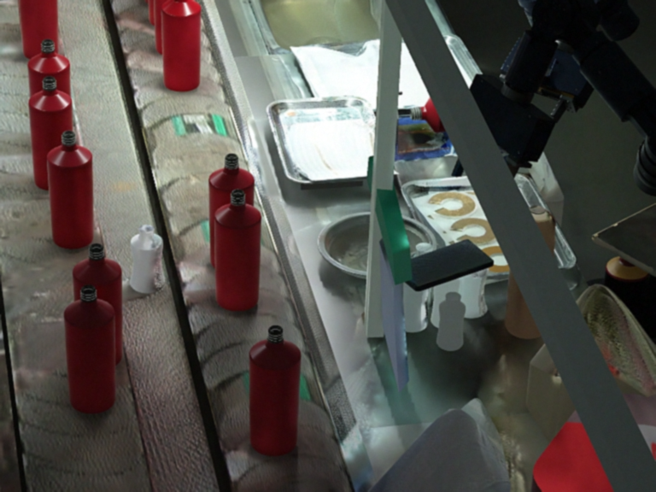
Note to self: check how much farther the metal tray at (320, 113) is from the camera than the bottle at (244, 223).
0.62 metres.

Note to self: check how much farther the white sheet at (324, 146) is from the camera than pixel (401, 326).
0.67 metres.

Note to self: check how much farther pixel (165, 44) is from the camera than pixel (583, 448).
1.05 metres.

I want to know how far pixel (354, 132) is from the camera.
4.00 metres.

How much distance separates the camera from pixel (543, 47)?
3.29 metres.

